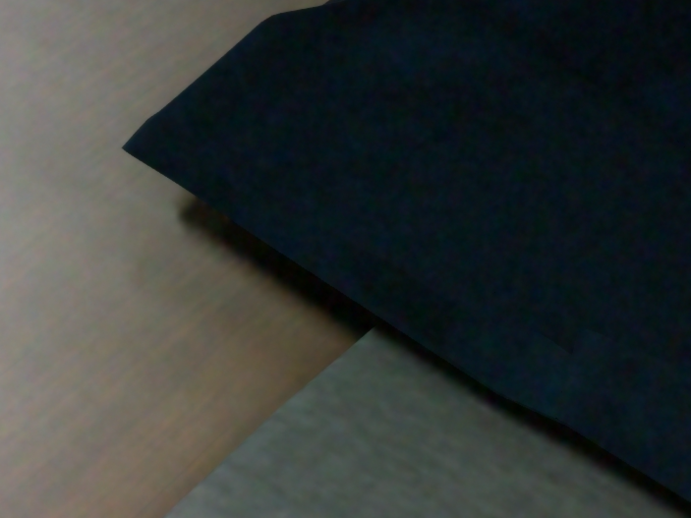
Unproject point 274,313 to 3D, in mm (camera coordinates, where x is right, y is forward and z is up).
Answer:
(-10, 379, -8)

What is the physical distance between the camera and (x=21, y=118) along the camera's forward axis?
0.387 metres

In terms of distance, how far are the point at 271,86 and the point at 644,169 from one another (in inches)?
2.41

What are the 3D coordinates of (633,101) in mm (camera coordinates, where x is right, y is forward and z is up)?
(46, 413, 25)

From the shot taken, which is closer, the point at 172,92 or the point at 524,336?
the point at 524,336

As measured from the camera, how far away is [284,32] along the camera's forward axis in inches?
15.52

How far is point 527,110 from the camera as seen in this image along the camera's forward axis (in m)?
0.404

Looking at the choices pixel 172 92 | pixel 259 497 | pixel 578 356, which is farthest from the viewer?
pixel 172 92

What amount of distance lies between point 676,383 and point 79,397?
88 mm

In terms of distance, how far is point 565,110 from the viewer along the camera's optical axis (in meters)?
0.407

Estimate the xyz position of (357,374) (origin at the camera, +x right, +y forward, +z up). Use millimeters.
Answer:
(2, 363, -16)

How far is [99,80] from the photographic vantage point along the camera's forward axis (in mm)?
403

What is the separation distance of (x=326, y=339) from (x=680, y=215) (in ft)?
0.204

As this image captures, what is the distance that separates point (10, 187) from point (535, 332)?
0.258 ft

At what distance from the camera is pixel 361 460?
34.9cm

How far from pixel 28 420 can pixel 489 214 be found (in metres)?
0.083

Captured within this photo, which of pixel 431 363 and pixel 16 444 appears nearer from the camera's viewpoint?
pixel 16 444

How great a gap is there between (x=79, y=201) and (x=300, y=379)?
4.2 centimetres

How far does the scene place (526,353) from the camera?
36.9 cm

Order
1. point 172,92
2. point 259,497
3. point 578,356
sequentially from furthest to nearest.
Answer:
1. point 172,92
2. point 578,356
3. point 259,497

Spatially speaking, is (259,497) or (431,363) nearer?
(259,497)

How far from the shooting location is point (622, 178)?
1.319 feet

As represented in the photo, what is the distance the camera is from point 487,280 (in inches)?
14.83
